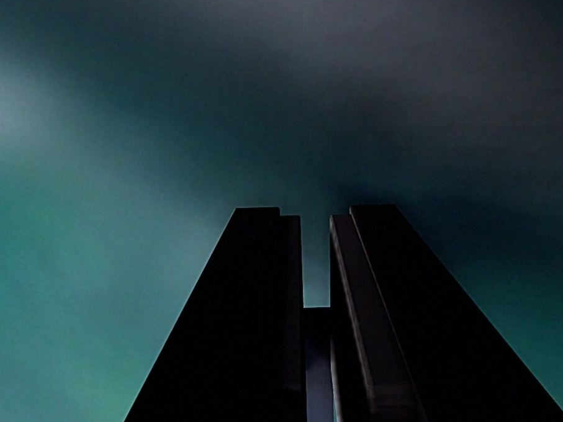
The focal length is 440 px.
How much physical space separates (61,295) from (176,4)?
90mm

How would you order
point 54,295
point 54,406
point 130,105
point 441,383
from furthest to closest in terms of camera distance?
point 54,406 → point 54,295 → point 130,105 → point 441,383

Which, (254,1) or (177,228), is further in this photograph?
(177,228)

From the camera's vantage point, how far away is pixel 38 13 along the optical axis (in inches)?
3.45

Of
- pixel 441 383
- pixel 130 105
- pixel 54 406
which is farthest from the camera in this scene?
pixel 54 406

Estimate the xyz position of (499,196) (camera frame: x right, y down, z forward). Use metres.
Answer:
(0.034, -0.002, 0.068)

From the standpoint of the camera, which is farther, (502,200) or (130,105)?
(130,105)

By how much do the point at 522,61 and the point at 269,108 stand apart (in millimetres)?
40

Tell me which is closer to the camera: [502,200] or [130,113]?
[502,200]

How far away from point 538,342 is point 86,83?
3.90 inches

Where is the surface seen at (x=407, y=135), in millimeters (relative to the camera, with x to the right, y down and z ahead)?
(20, -12, 69)

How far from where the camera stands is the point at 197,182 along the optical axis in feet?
0.296

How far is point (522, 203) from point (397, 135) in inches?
0.86

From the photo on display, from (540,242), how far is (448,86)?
29mm

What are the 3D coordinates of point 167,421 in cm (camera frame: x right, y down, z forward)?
(-0.7, 1.3, 2.7)

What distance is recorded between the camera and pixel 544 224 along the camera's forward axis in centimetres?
6.7

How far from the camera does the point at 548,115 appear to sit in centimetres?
6.1

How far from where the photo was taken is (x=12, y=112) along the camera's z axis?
102 mm

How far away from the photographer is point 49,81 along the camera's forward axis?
0.094m

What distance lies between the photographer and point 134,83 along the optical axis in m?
0.086

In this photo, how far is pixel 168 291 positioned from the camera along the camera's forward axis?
108 millimetres

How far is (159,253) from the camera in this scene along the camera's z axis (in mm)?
103
